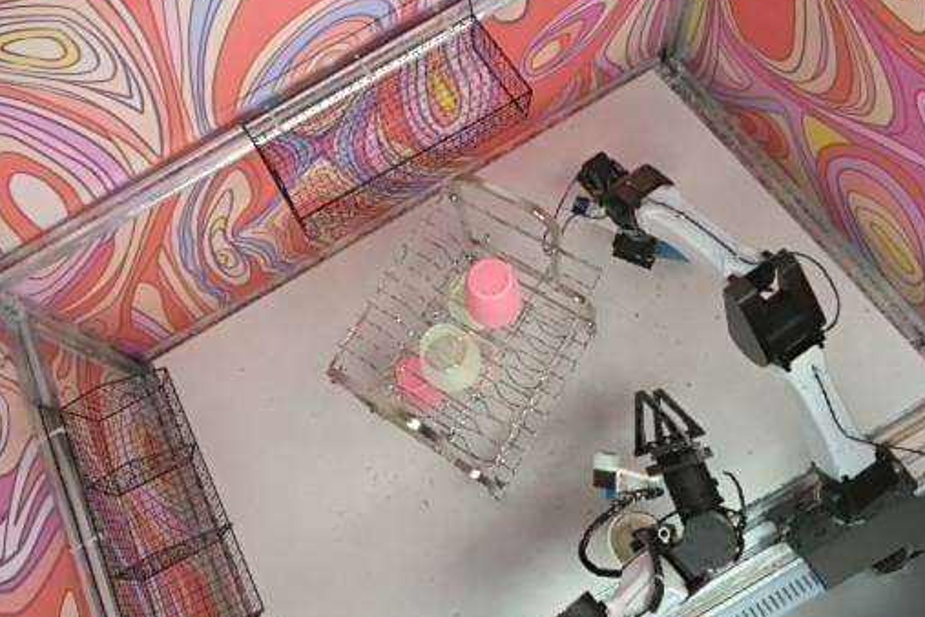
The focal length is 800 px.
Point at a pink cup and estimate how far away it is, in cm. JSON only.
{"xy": [493, 307], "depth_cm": 102.7}
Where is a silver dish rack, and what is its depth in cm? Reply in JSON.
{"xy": [402, 418], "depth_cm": 94.9}
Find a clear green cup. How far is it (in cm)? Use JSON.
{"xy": [458, 358], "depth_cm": 100.3}
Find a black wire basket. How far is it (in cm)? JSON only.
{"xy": [112, 577], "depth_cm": 97.1}
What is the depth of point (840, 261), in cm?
132.4
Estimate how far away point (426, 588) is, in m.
1.237
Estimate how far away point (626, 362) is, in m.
1.307
